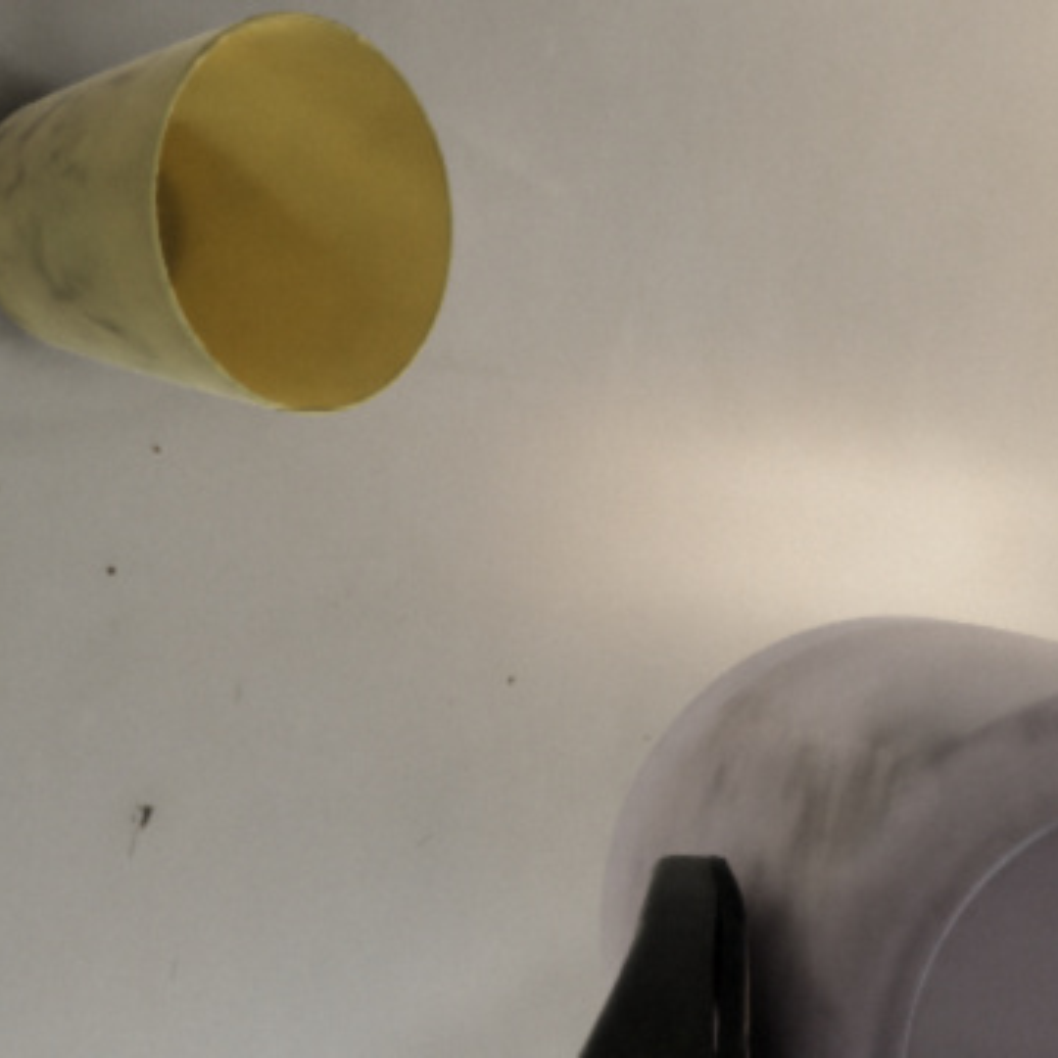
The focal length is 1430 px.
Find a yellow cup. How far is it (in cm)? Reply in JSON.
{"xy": [295, 145], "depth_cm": 31.8}
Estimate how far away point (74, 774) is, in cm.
34.2
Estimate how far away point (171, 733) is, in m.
0.363
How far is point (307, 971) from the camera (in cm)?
40.8
